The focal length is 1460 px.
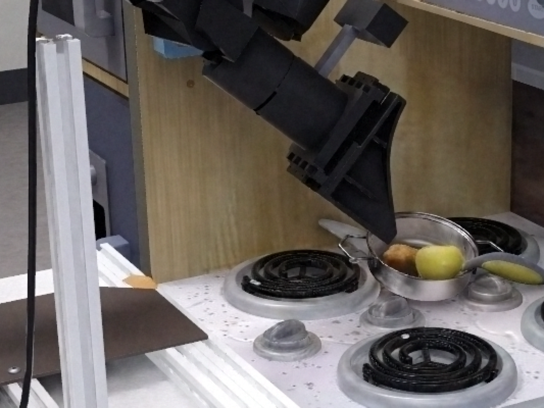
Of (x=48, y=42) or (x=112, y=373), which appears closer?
(x=48, y=42)

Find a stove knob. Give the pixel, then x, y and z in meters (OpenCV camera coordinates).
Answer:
(485, 285), at (0.178, 0.068, 1.226)

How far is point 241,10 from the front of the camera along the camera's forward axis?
1095mm

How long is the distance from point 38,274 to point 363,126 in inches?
11.47

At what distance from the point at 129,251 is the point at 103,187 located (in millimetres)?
71

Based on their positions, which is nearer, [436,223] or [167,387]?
[167,387]

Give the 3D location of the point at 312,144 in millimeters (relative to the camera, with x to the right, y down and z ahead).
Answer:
(32, -47, 1157)

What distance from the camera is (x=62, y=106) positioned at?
29.85 inches

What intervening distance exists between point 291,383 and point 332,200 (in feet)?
0.497

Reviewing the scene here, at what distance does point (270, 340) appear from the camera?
113.9cm

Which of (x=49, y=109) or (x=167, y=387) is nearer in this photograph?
(x=49, y=109)

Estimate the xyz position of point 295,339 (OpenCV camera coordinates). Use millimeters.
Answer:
(18, 105, 1140)

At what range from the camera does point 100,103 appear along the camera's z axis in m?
1.331

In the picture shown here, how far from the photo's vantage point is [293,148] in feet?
3.936

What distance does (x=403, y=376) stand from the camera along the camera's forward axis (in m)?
1.057

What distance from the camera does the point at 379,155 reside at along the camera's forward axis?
1170 mm

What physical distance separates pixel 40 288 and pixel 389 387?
294mm

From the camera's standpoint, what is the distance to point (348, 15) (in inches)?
46.36
